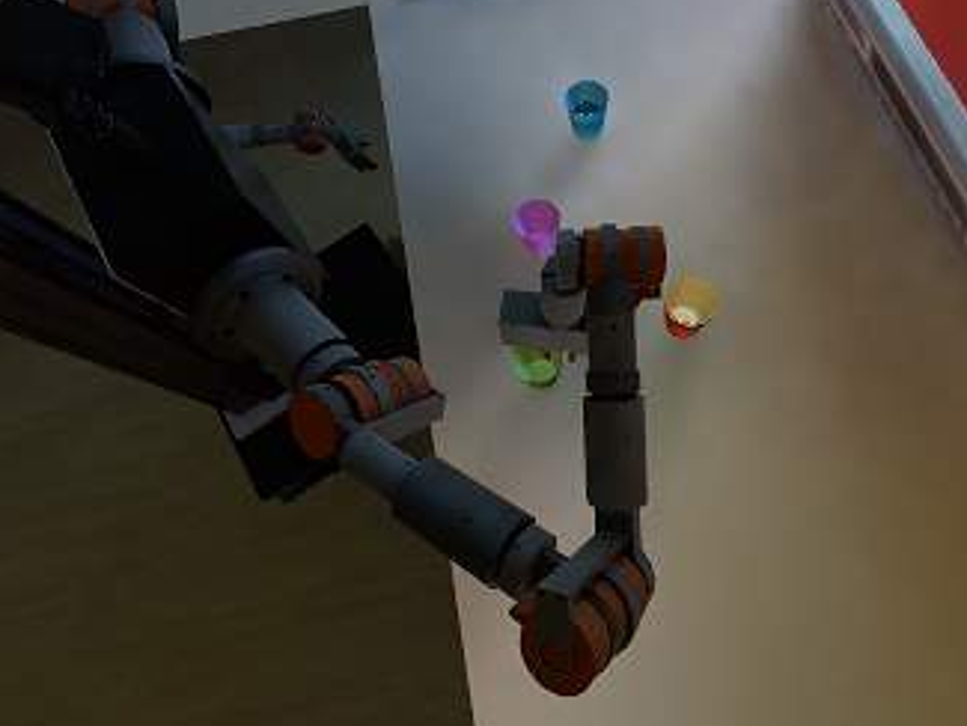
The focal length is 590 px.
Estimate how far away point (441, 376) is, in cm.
94.4
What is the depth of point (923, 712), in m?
0.73
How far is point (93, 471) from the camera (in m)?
1.71
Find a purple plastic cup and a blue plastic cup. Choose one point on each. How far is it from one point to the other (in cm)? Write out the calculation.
Purple plastic cup: pixel (540, 233), depth ~ 102.2 cm
Blue plastic cup: pixel (584, 105), depth ~ 106.9 cm
Offset across the image ~ 25.3 cm
Depth offset = 106.9 - 102.2 = 4.7 cm
Distance = sqrt(offset across the image**2 + depth offset**2) = sqrt(25.3**2 + 4.7**2) = 25.7 cm
